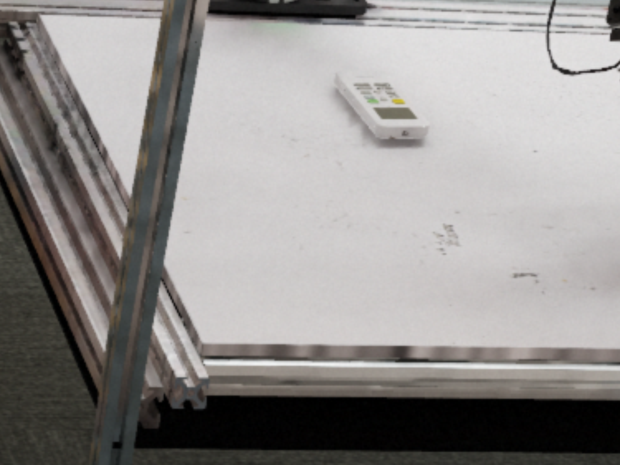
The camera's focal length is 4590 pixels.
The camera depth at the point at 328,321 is 3.98 m.
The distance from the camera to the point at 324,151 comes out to 4.31 m.
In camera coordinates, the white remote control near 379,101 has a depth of 4.39 m.
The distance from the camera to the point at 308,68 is 4.49 m.
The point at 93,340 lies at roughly 3.98 m from the camera.
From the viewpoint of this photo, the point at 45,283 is 4.15 m away.
